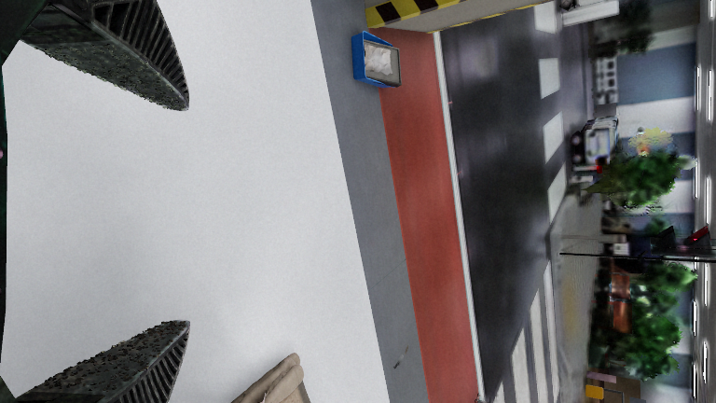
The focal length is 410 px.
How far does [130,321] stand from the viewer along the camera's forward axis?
0.883 ft

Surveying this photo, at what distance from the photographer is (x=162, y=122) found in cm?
28.9

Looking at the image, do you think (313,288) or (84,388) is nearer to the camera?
(84,388)

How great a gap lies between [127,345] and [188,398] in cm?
17.9

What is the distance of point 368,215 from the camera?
78.83 inches

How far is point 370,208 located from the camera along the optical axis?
2.02m

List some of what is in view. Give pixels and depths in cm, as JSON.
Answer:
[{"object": "blue bin", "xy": [359, 71], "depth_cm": 189.0}, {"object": "paper", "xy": [379, 60], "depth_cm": 195.8}]

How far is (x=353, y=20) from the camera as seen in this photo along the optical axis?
6.349ft

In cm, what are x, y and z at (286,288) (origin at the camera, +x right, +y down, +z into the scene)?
(-6.7, 8.2, 38.8)

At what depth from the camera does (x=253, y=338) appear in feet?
1.16

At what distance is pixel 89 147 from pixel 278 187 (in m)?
0.16

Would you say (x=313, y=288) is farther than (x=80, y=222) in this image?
Yes

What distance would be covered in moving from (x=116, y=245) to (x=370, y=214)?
176.8 cm

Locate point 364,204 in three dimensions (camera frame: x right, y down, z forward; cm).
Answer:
(3.3, 1.6, 197.7)

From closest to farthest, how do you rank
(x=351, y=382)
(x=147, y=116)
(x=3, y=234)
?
(x=3, y=234)
(x=147, y=116)
(x=351, y=382)

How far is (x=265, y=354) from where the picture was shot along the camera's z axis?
36.5 centimetres

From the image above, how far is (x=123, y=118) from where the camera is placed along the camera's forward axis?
267mm

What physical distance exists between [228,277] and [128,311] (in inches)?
3.15
